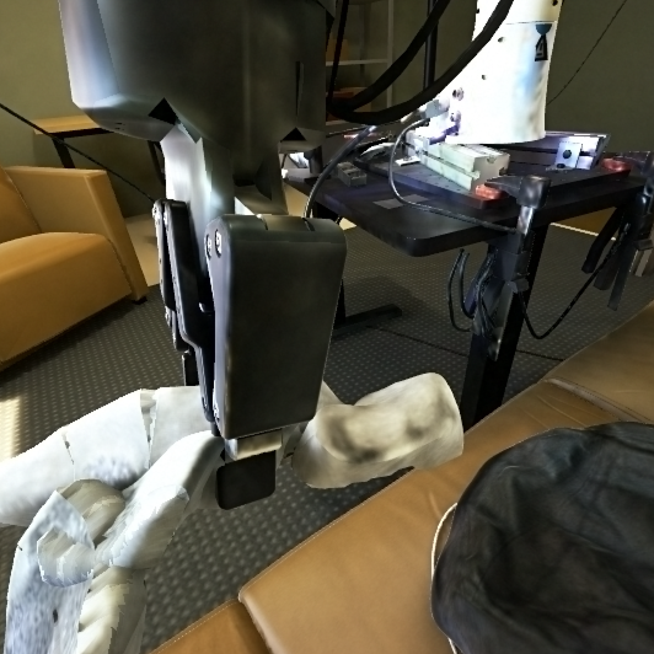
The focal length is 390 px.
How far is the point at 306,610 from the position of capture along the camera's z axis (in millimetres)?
384

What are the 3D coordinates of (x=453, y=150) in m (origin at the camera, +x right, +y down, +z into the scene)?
(0.189, -0.261, 0.595)

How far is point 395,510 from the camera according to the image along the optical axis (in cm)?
45.7

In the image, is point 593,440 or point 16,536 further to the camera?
point 16,536

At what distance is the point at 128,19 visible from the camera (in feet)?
0.306

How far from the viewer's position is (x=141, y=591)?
0.119 m

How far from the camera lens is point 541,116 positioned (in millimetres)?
596

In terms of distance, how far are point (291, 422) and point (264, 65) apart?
3.59 inches

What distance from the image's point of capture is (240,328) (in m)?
0.086

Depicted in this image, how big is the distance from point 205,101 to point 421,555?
44.0 centimetres

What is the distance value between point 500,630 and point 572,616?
5.3 centimetres

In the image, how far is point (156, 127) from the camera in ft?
0.376

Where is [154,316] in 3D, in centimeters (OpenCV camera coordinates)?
(-81.7, -4.2, 188.5)

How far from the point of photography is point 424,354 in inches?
58.15

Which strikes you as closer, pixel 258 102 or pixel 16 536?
pixel 258 102

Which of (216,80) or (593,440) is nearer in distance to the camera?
(216,80)

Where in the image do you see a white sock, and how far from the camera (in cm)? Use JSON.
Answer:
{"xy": [85, 531], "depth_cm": 13.7}

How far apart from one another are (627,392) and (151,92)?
29.38 inches
